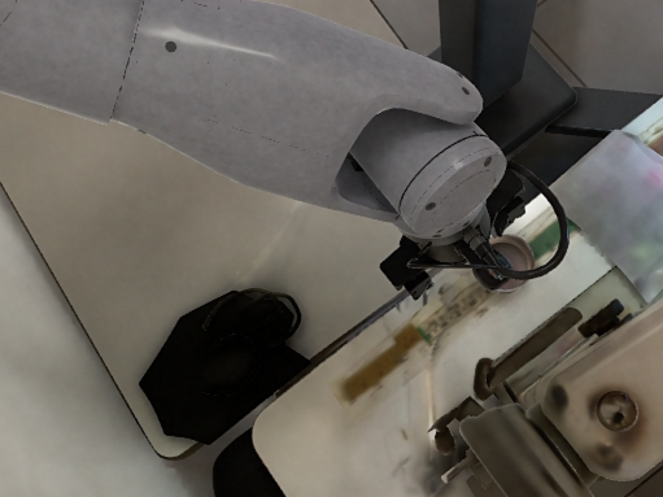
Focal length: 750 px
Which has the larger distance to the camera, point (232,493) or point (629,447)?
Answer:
point (232,493)
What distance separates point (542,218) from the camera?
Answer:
79.5 centimeters
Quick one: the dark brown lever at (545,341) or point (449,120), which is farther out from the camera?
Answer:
the dark brown lever at (545,341)
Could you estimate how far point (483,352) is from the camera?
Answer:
78.0 centimeters
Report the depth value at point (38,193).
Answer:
91.0 centimeters
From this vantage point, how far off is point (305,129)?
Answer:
43.4 centimeters
